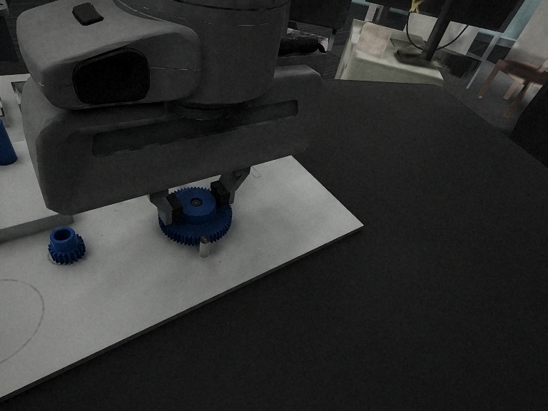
Camera-to-small blue toothed ring at (70, 241) range? Tell me briefly. Maybe 9.3 inches.
Which of the spot at pixel (252, 76) and the spot at pixel (73, 282) is the camera farther from? Answer in a sentence. I'd go with the spot at pixel (73, 282).
Straight-line distance, the spot at pixel (472, 158) to the small blue toothed ring at (70, 241)? Answer in a sentence. It comes to 19.8 inches.
What's the depth to the monitor at (474, 10)? Answer in a sentence. The depth is 54.9 inches.
